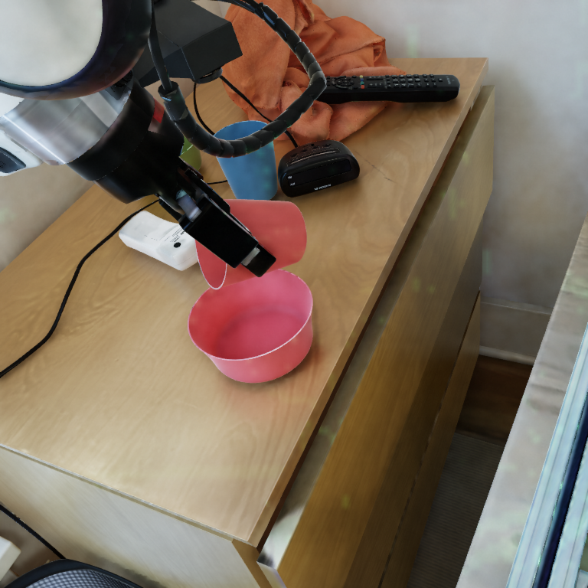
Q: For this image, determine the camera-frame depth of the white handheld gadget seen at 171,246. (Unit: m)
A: The picture puts the white handheld gadget seen at 171,246 at a depth of 0.667 metres.
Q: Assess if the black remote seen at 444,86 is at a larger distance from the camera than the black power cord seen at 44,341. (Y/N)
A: Y
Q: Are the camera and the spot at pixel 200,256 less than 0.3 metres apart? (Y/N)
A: N
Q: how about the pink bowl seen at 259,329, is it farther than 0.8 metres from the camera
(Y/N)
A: N
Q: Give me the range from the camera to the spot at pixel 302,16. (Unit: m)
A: The estimated depth of the spot at pixel 302,16 from the camera is 0.865 metres.
